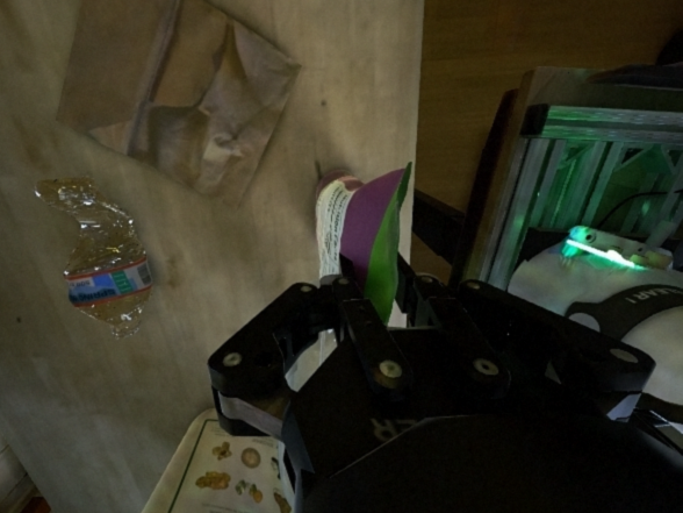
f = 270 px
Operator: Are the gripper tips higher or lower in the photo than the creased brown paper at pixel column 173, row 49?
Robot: lower
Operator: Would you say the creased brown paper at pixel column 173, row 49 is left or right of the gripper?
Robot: left
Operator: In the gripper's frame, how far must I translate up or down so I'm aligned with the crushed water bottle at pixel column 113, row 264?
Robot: 49 mm down
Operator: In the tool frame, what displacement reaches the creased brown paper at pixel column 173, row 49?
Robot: 167 mm left; 158 mm up; 139 mm forward
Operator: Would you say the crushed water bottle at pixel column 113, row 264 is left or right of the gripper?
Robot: left
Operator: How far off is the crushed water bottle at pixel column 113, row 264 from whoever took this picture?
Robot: 295 mm
